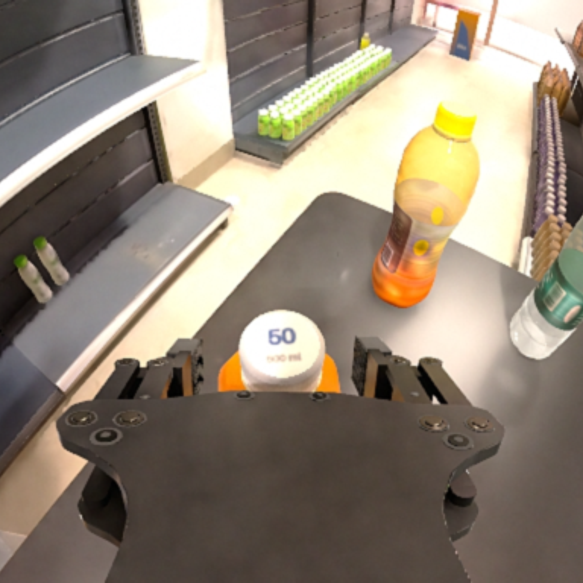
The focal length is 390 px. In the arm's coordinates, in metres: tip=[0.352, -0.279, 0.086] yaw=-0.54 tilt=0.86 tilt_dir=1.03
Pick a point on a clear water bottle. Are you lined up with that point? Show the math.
Clear water bottle: pixel (564, 295)
Where the gripper would land if lowered vertically: (278, 388)
Offset right in the picture ≈ 0.261 m
Offset up in the picture ≈ 0.107 m
Picture right, in the arm's axes = (cos(yaw), sin(yaw)) = (cos(-0.54), sin(-0.54)) = (0.858, -0.514)
Picture up, in the arm's axes = (-sin(yaw), cos(yaw)) = (0.514, 0.858)
Move = offset right · picture right + offset up · picture up = 0.261 · (0.858, -0.514) + 0.107 · (0.514, 0.858) = (0.279, -0.042) m
Target = tip + move = (0.352, -0.279) + (0.279, -0.042) = (0.631, -0.321) m
Distance to move = √(0.279² + (-0.042)²) = 0.282 m
Lined up (within 0.02 m)? 0.282 ≥ 0.02, so no
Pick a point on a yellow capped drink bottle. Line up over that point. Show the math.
Yellow capped drink bottle: pixel (427, 189)
Where the gripper would land if lowered vertically: (278, 388)
Offset right in the picture ≈ 0.118 m
Offset up in the picture ≈ 0.167 m
Picture right, in the arm's axes = (cos(yaw), sin(yaw)) = (cos(-0.54), sin(-0.54)) = (0.858, -0.514)
Picture up, in the arm's axes = (-sin(yaw), cos(yaw)) = (0.514, 0.858)
Move = offset right · picture right + offset up · picture up = 0.118 · (0.858, -0.514) + 0.167 · (0.514, 0.858) = (0.187, 0.083) m
Target = tip + move = (0.352, -0.279) + (0.187, 0.083) = (0.539, -0.196) m
Distance to move = √(0.187² + 0.083²) = 0.205 m
Lined up already (within 0.02 m)? 0.205 ≥ 0.02, so no
